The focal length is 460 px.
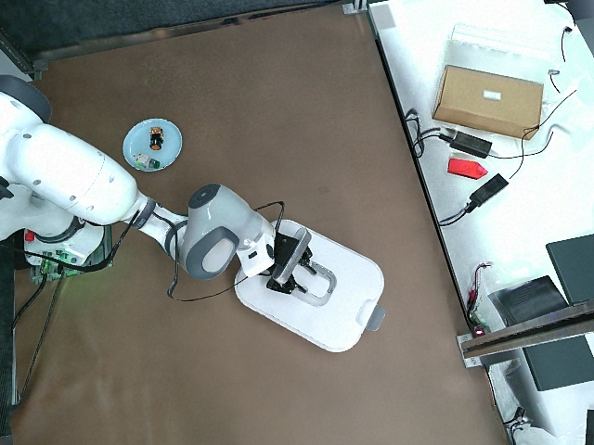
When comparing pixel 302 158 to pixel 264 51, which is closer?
pixel 302 158

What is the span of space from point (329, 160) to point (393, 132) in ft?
0.715

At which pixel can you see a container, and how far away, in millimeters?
(376, 317), 1085 millimeters

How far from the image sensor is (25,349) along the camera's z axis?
1222 mm

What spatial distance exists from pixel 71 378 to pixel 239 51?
111.6 centimetres

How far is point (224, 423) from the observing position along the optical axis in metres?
1.137

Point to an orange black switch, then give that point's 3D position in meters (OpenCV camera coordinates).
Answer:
[158,132], at (-0.427, -0.278, 1.401)

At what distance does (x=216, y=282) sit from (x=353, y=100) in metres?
0.708

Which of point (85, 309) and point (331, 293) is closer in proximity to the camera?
point (331, 293)

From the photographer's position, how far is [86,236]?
48.92 inches

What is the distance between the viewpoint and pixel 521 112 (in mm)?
1344

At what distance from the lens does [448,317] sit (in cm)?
120.2

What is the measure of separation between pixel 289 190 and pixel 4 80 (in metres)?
0.789

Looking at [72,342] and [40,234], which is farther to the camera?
[72,342]

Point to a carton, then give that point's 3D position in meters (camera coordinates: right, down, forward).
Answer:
[484, 112], at (0.554, -0.326, 1.349)

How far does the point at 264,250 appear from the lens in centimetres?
90.0

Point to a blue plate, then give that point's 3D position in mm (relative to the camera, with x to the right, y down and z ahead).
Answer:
(142, 141), at (-483, -254, 1426)

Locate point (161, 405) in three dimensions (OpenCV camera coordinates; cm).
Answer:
(-34.5, 46.5, 115.8)

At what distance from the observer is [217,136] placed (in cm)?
142.4

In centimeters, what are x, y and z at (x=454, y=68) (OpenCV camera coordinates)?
(48.5, -47.6, 140.5)

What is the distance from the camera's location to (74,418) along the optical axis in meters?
1.156
